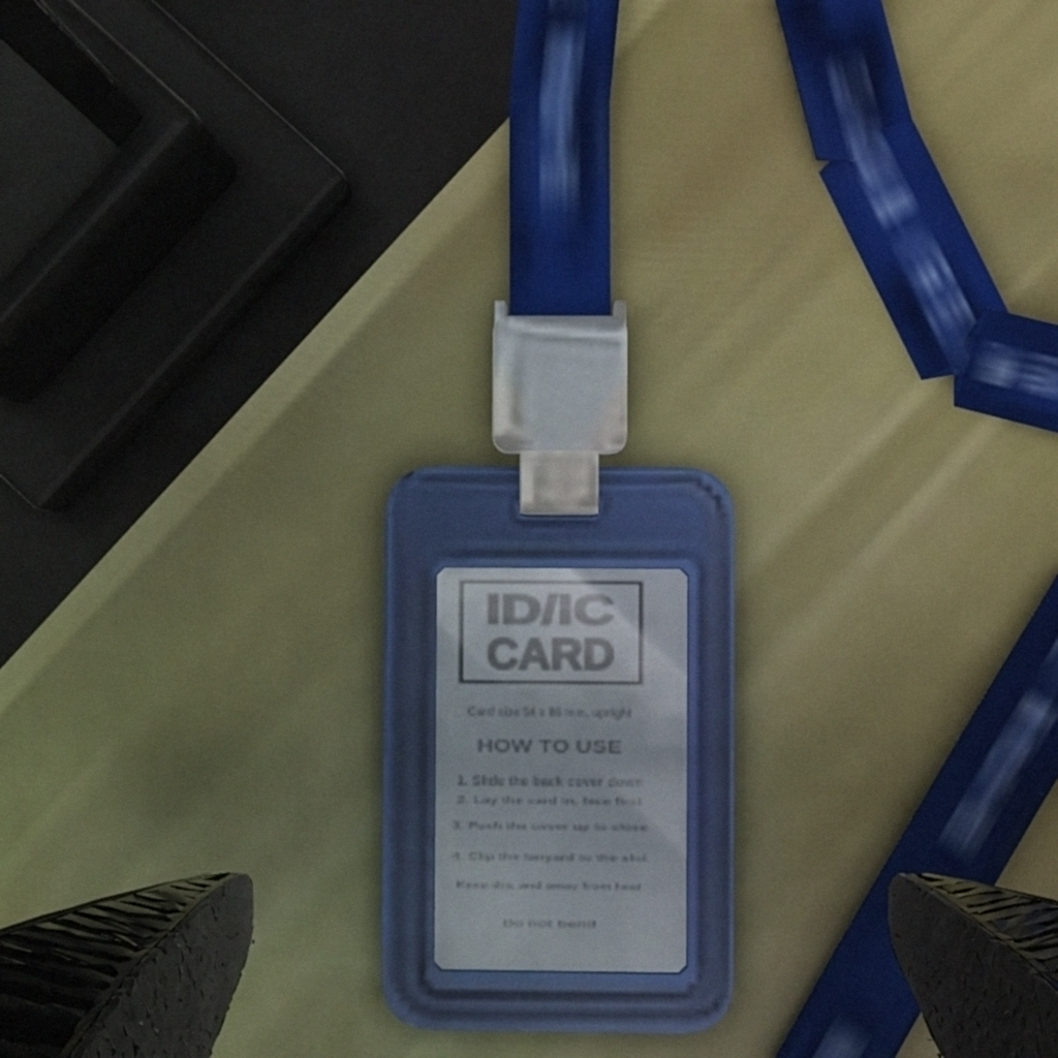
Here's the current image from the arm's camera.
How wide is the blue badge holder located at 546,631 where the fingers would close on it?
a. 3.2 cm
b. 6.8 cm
b

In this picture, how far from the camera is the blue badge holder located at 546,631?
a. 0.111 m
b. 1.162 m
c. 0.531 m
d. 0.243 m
d

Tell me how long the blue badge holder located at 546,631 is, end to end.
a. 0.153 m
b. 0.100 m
b

